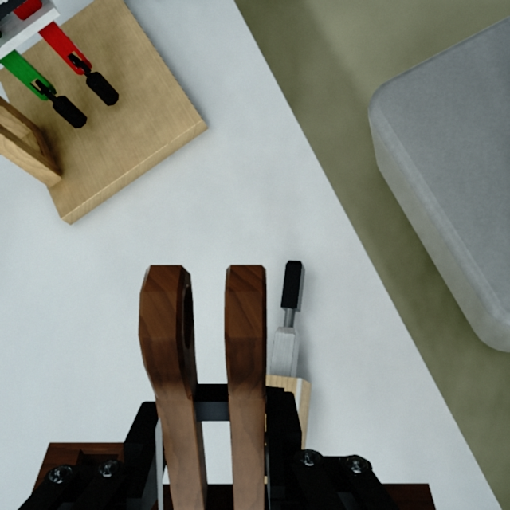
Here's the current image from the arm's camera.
Input: how much sideways and how much vertical for the gripper to target the long green bar at <13, 60>
(A) 13.9 centimetres right, 10.9 centimetres down
(B) 13.9 centimetres left, 10.9 centimetres up
(C) 13.9 centimetres right, 10.9 centimetres up
(D) 13.9 centimetres left, 10.9 centimetres down
Output: (B)
Input: how much sideways and how much vertical for the gripper to target the small black hook at <113, 96>
(A) 9.2 centimetres right, 8.9 centimetres up
(B) 9.2 centimetres right, 8.9 centimetres down
(C) 9.2 centimetres left, 8.9 centimetres up
(D) 9.2 centimetres left, 8.9 centimetres down
Output: (C)
Input: how much sideways and how much vertical for the gripper to target the red hook at <57, 41>
(A) 11.3 centimetres left, 12.1 centimetres up
(B) 11.3 centimetres left, 12.1 centimetres down
(C) 11.3 centimetres right, 12.1 centimetres down
(D) 11.3 centimetres right, 12.1 centimetres up
Output: (A)
Input: How far is the small black hook at <113, 96> beyond where the jaws currently end, along the gripper axis?
(A) 15.0 centimetres
(B) 51.0 centimetres
(C) 27.6 centimetres
(D) 8.1 centimetres
Output: (C)
Input: Depth of the long green bar at <13, 60> from the viewer?
(A) 16.5 centimetres
(B) 33.2 centimetres
Output: (B)
